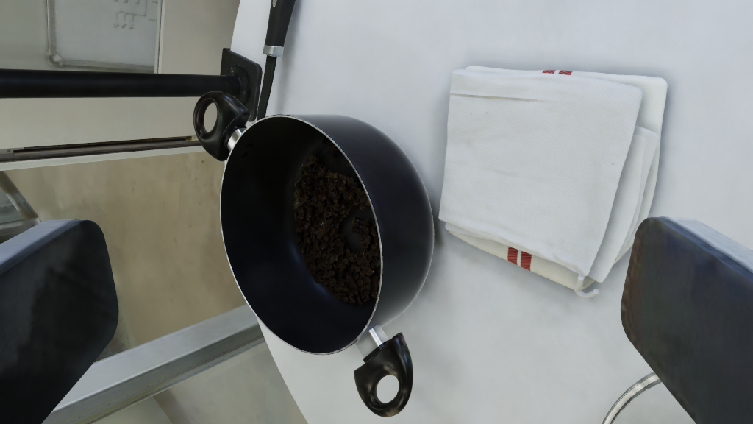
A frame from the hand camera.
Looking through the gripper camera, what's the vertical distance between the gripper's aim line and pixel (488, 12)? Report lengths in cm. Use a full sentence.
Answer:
Looking through the wrist camera, the vertical separation between the gripper's forward line and pixel (488, 12) is 4.8cm up.
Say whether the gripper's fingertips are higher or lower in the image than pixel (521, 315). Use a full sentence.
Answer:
The gripper's fingertips are higher in the image.
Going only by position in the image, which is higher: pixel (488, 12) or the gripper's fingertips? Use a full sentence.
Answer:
In the image, pixel (488, 12) appears higher than the gripper's fingertips.
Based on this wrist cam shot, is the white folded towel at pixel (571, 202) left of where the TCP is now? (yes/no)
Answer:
no
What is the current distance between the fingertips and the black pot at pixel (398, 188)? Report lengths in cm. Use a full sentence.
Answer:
From the fingertips, the distance to the black pot at pixel (398, 188) comes to 34.1cm.
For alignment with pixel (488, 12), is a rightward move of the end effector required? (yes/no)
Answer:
yes
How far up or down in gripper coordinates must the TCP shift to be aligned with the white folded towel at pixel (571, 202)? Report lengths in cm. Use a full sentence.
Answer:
The TCP, moving up or down in the end effector's frame to center on the white folded towel at pixel (571, 202), needs to go 8.9cm down.
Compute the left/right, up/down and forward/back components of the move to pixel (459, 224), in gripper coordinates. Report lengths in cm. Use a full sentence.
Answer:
In the gripper's frame, the offset from the fingertips to pixel (459, 224) is 7.8cm right, 13.4cm down and 32.9cm forward.
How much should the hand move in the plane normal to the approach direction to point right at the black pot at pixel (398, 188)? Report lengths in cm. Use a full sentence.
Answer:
The in-plane displacement from the gripper axis to the black pot at pixel (398, 188) amounts to 2.1cm right and 9.8cm down.
